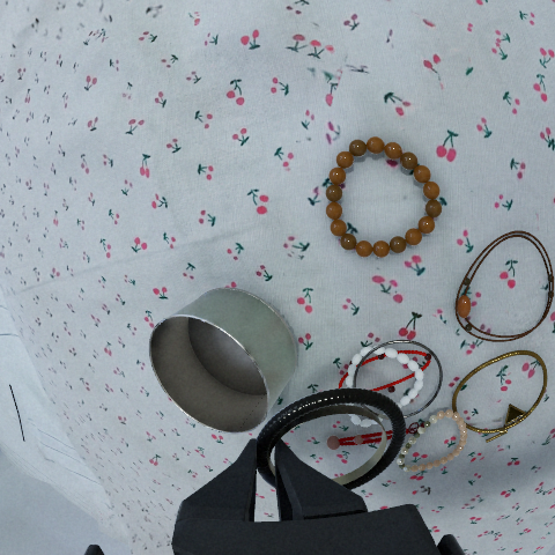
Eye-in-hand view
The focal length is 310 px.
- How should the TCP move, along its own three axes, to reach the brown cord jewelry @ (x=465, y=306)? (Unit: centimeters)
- Right: 12.5 cm, up: 6.7 cm, forward: 2.7 cm
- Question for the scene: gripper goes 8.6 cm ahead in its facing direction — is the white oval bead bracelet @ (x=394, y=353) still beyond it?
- Nope
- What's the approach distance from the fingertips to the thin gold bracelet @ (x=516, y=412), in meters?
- 0.009 m
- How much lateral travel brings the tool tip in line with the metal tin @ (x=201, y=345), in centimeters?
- Left: 5.2 cm
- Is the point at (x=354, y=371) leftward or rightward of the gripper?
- Right
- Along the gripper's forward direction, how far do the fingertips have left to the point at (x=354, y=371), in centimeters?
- 6.6 cm
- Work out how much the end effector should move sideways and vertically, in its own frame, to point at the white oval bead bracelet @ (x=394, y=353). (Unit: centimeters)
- Right: 8.9 cm, up: 3.0 cm
